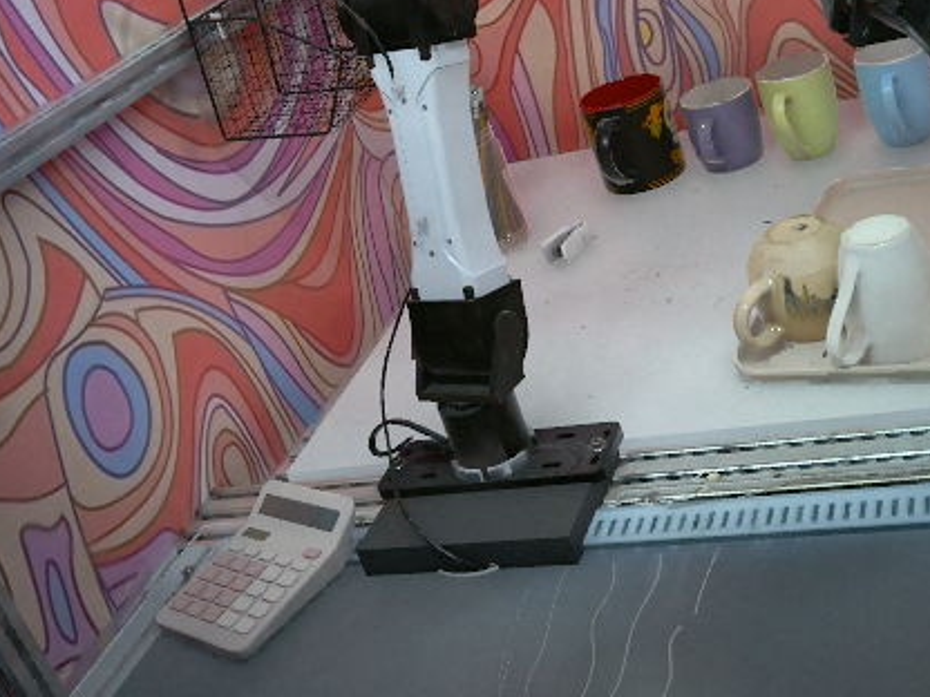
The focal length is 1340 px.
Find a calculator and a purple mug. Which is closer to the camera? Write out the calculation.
Calculator: at (276, 557), depth ≈ 107.0 cm
Purple mug: at (707, 112), depth ≈ 151.1 cm
Compare the depths: 107.0 < 151.1
Closer to the camera: calculator
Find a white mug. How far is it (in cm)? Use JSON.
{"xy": [893, 273], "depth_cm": 104.1}
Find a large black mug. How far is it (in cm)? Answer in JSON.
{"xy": [642, 119], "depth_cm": 153.6}
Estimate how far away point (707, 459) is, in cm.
104.6
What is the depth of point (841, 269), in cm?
107.0
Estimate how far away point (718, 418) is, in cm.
108.5
